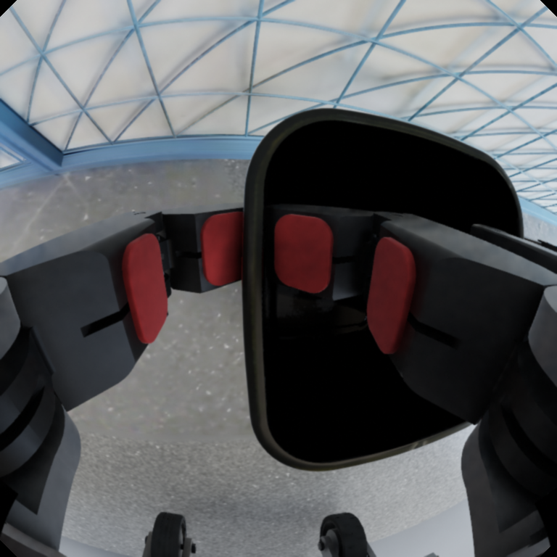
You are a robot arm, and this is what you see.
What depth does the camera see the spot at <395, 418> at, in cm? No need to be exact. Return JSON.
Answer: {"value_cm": 18}
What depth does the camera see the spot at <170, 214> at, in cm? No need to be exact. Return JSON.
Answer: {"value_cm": 11}
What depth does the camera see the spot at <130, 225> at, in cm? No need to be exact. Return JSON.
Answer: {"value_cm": 8}
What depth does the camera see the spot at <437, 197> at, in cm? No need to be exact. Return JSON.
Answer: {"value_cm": 22}
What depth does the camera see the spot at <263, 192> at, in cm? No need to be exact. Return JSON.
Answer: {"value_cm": 12}
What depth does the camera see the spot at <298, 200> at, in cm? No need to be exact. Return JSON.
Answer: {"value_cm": 28}
